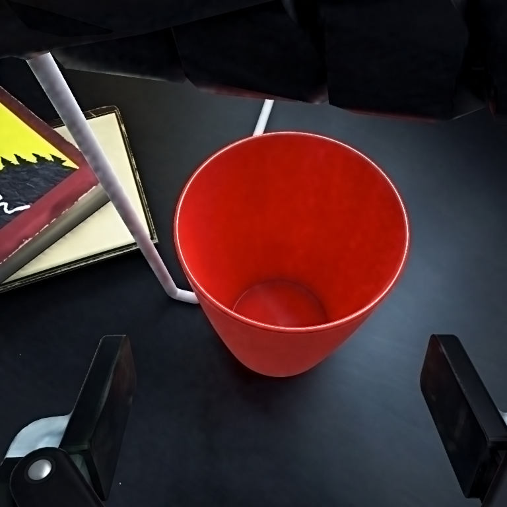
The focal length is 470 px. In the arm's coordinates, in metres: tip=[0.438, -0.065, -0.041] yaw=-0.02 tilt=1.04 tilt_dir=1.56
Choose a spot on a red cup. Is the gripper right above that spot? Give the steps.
Red cup: pixel (329, 255)
Where the gripper would land: (273, 363)
Error right in the image: about 0.027 m
Error up in the image: about 0.052 m
Image right, in the arm's axes = (cos(yaw), sin(yaw)) = (cos(-0.02), sin(-0.02)) = (1.000, -0.020)
Image up, in the arm's axes = (-sin(yaw), cos(yaw)) = (0.020, 1.000)
Move = error right * image right + error up * image up = 0.027 * (1.000, -0.020) + 0.052 * (0.020, 1.000) = (0.028, 0.051) m
Goal = tip + move = (0.438, -0.065) + (0.028, 0.051) = (0.466, -0.014) m
Distance to move = sqrt(0.028^2 + 0.051^2) = 0.058 m
Lined up (within 0.02 m)? 0.058 >= 0.02, so no
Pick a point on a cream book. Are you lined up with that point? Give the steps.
Cream book: pixel (79, 249)
Where the gripper would land: (273, 363)
Error right in the image: about -0.098 m
Error up in the image: about 0.067 m
Image right, in the arm's axes = (cos(yaw), sin(yaw)) = (cos(-0.02), sin(-0.02)) = (1.000, -0.020)
Image up, in the arm's axes = (-sin(yaw), cos(yaw)) = (0.020, 1.000)
Move = error right * image right + error up * image up = -0.098 * (1.000, -0.020) + 0.067 * (0.020, 1.000) = (-0.097, 0.069) m
Goal = tip + move = (0.438, -0.065) + (-0.097, 0.069) = (0.341, 0.004) m
Distance to move = sqrt((-0.097)^2 + 0.069^2) = 0.119 m
Lined up (within 0.02 m)? 0.119 >= 0.02, so no
